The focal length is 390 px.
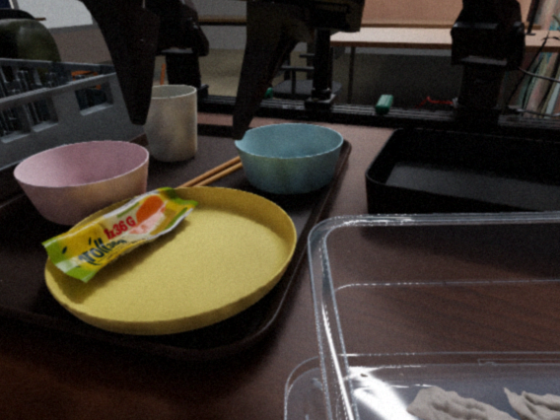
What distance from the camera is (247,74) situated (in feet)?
0.713

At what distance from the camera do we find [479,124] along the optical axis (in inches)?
23.42

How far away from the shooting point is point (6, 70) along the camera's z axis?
4.276 ft

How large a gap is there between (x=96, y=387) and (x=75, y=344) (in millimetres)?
41

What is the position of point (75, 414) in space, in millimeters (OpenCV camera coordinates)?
(-108, 108, 208)

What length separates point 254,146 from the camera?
474 mm

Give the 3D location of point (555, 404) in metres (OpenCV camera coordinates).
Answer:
(0.136, 0.096, 0.190)

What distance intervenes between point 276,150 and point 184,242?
0.654 feet

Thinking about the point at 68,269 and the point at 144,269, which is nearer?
the point at 68,269

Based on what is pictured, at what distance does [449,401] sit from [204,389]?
12.9 cm

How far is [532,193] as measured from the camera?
16.49 inches

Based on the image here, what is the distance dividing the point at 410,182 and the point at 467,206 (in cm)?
12.6

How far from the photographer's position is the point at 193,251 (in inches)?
12.83

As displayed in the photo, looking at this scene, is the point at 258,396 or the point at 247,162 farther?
the point at 247,162

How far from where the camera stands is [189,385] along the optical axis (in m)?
0.222

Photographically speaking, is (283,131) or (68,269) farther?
(283,131)

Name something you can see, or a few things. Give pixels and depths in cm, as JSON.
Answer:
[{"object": "white cup", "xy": [179, 125], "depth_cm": 48.1}, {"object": "wooden chopstick", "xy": [225, 175], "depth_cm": 46.2}, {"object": "light blue bowl", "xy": [291, 152], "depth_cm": 49.4}, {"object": "pale pink bowl", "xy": [73, 175], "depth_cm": 43.2}]

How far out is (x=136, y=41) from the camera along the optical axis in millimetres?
234
